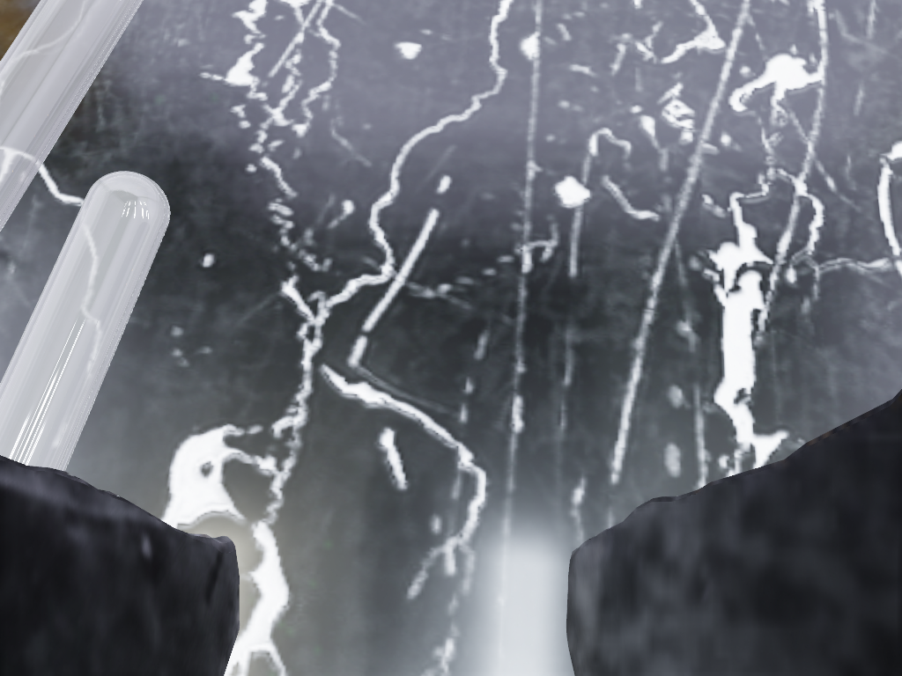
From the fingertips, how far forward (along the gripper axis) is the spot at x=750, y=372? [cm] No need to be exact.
About 6 centimeters along the axis.
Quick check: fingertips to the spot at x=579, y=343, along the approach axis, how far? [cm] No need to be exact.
6 centimeters.
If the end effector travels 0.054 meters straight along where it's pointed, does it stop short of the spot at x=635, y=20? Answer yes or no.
Yes.
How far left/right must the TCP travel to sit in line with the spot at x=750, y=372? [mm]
It's 63 millimeters to the right.
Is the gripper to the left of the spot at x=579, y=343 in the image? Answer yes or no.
Yes.
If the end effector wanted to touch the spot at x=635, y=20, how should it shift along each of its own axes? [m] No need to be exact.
Move the gripper 0.05 meters to the right, 0.06 meters up and 0.10 meters forward.
